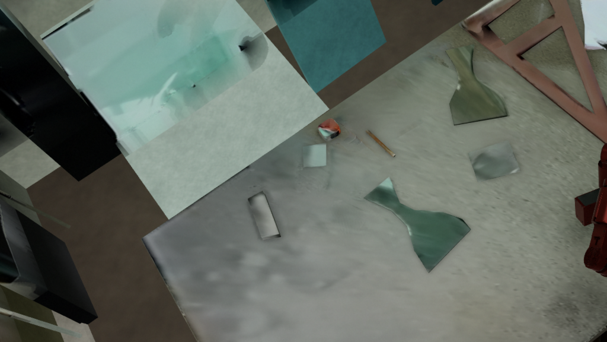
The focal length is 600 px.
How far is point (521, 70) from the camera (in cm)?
204.0
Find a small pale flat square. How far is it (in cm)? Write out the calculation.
Position in the image: (312, 158)
Endpoints: (303, 155), (325, 154)
Size in pixels = sqrt((325 - 303)**2 + (155 - 154)**2) = 22 px
Actual size ~ 8.0 cm
Distance from the camera = focal length * actual size / size in pixels = 600 * 8.0 / 22 = 218.2 cm
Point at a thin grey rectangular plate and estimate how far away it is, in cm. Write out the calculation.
Position in the image: (502, 158)
Endpoints: (473, 168), (514, 155)
Size in pixels = sqrt((514 - 473)**2 + (168 - 155)**2) = 43 px
Actual size ~ 13.6 cm
Distance from the camera = focal length * actual size / size in pixels = 600 * 13.6 / 43 = 189.8 cm
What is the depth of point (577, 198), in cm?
160.2
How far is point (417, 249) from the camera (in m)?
1.82
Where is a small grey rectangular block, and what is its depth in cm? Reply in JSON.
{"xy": [264, 225], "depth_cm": 194.2}
